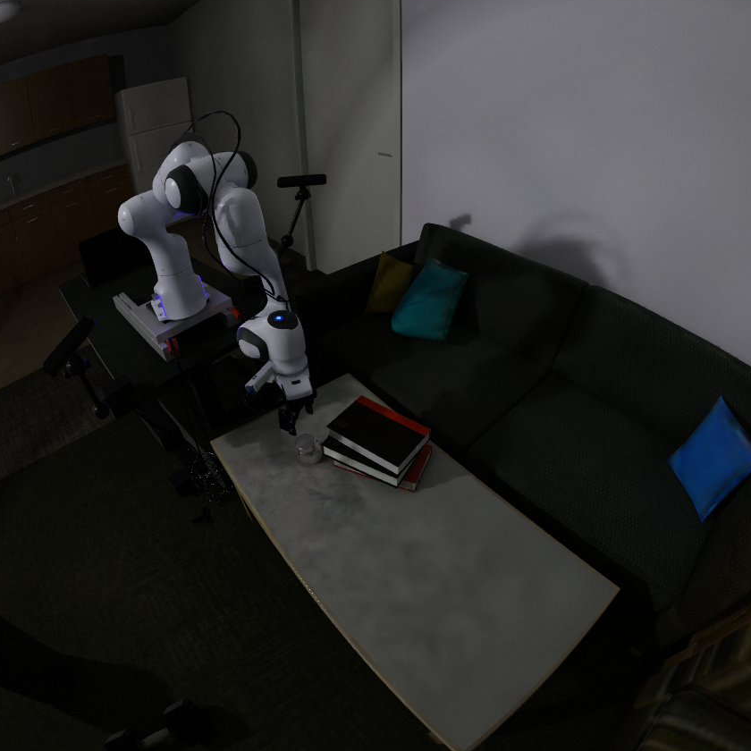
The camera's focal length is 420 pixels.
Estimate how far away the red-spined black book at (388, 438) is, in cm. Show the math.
True size ≈ 24.4 cm
Endpoints: (342, 412), (417, 455)
Size in pixels = sqrt((417 - 342)^2 + (455 - 412)^2) = 86 px
Distance from the camera = focal length * true size / size in pixels = 420 * 24.4 / 86 = 119.2 cm
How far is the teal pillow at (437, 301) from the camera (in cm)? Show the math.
True size ≈ 21.1 cm
Endpoints: (406, 291), (455, 308)
Size in pixels = sqrt((455 - 406)^2 + (308 - 291)^2) = 52 px
Distance from the camera = focal length * true size / size in pixels = 420 * 21.1 / 52 = 170.4 cm
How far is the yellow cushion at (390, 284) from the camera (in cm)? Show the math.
True size ≈ 23.9 cm
Endpoints: (383, 312), (398, 260)
Size in pixels = sqrt((398 - 383)^2 + (312 - 260)^2) = 54 px
Distance from the camera = focal length * true size / size in pixels = 420 * 23.9 / 54 = 185.9 cm
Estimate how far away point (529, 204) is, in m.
1.619
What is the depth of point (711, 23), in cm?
74.7
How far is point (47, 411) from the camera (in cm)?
193.3
